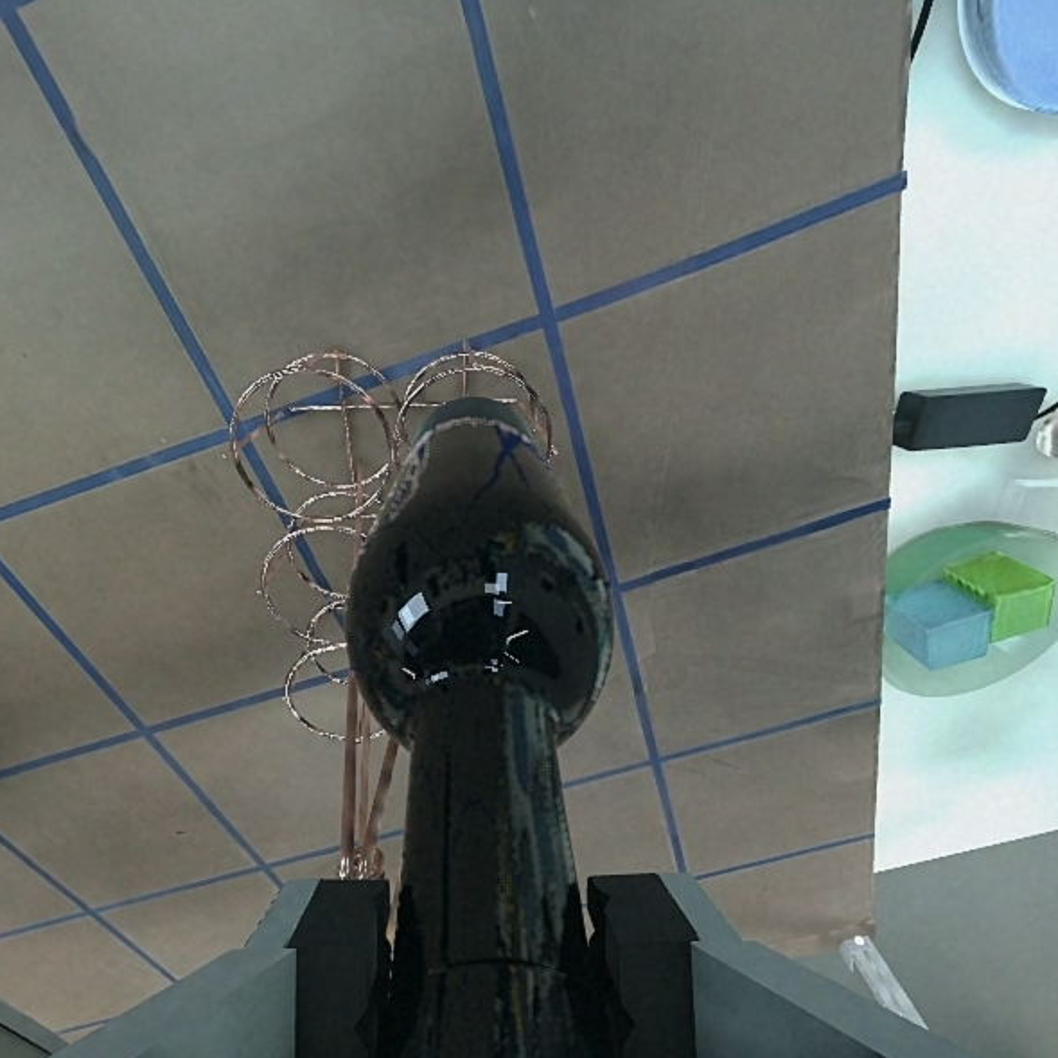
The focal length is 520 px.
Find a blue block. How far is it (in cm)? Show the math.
Position in the image: (940, 624)
Edges: (920, 662), (962, 592)
Apparent size = sqrt((962 - 920)^2 + (662 - 592)^2) = 82 px
Real size: about 8.5 cm
Distance from the camera = focal length * real size / apparent size = 520 * 8.5 / 82 = 53.9 cm
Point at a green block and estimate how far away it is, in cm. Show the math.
Position in the image: (1017, 599)
Edges: (989, 551), (1015, 635)
Apparent size = sqrt((1015 - 989)^2 + (635 - 551)^2) = 88 px
Real size: about 8.8 cm
Distance from the camera = focal length * real size / apparent size = 520 * 8.8 / 88 = 52.0 cm
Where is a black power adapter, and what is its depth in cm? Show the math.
Position in the image: (933, 415)
Edges: (967, 386), (972, 447)
Apparent size = sqrt((972 - 967)^2 + (447 - 386)^2) = 61 px
Real size: about 5.6 cm
Distance from the camera = focal length * real size / apparent size = 520 * 5.6 / 61 = 47.7 cm
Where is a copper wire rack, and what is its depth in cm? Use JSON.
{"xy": [347, 872], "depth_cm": 12.4}
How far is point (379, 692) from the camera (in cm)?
11.1
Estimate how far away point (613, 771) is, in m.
0.574
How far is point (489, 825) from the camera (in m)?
0.073
